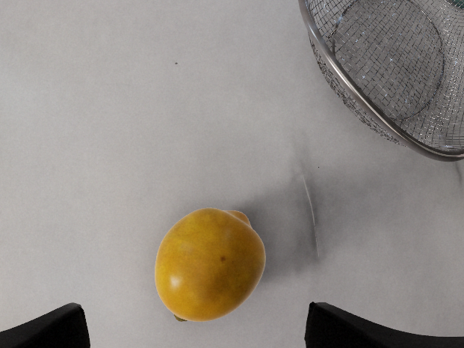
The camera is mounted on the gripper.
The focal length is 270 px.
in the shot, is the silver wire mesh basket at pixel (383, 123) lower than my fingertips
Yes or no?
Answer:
No.
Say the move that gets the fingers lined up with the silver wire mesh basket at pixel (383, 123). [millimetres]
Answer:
Right: 99 mm, then up: 82 mm.
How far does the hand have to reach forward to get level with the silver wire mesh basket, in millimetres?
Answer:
34 mm.
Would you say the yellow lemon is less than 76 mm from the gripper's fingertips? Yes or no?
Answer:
Yes.
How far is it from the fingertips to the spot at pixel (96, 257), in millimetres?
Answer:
110 mm.
